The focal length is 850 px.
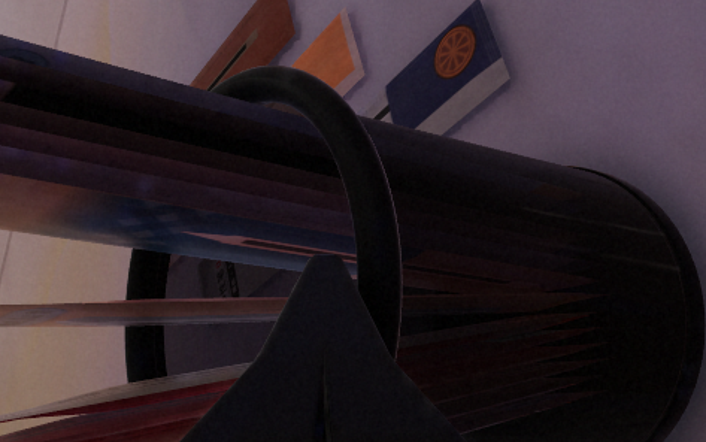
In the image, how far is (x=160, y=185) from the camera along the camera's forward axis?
0.457ft

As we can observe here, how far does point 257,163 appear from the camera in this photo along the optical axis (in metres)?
0.154

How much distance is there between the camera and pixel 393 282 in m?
0.128

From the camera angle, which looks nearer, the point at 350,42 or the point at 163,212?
the point at 163,212

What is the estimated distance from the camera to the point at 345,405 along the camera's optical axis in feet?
0.276

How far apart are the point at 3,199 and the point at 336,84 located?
0.629ft

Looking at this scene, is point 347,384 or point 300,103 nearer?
point 347,384

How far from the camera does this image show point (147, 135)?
14.0 centimetres

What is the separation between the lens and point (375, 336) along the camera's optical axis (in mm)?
99

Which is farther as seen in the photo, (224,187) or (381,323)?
(224,187)

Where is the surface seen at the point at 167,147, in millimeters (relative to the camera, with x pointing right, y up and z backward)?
(-32, 13, -144)

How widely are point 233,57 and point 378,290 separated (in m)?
0.263

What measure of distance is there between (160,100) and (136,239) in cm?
2.6

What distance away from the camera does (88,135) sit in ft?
0.448

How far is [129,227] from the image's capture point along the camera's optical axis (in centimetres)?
14.6

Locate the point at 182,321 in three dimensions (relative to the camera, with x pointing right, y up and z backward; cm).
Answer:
(-3.0, -1.8, -14.8)

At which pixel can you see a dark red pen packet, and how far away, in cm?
(175, 430), 13.5 cm

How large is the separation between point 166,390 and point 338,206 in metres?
0.053
